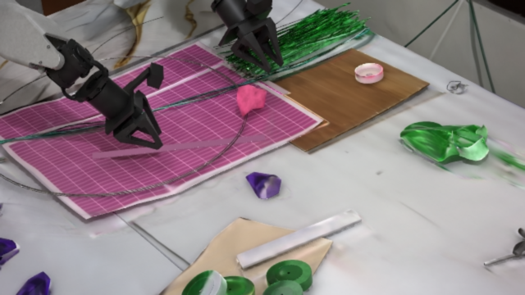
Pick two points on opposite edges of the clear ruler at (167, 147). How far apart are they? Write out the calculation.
True size ≈ 25.3 cm
Opposite edges: (92, 156), (234, 140)
Size in the image = √((234 - 92)² + (156 - 140)²) = 143 px
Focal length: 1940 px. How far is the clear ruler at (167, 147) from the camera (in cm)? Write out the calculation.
Distance from the camera = focal length · true size / size in the image = 1940 · 25.3 / 143 = 343.2 cm
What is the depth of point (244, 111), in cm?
349.8
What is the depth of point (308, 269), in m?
3.053
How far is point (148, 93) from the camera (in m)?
3.645
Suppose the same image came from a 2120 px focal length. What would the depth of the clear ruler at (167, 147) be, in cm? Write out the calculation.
Distance from the camera = focal length · true size / size in the image = 2120 · 25.3 / 143 = 375.1 cm
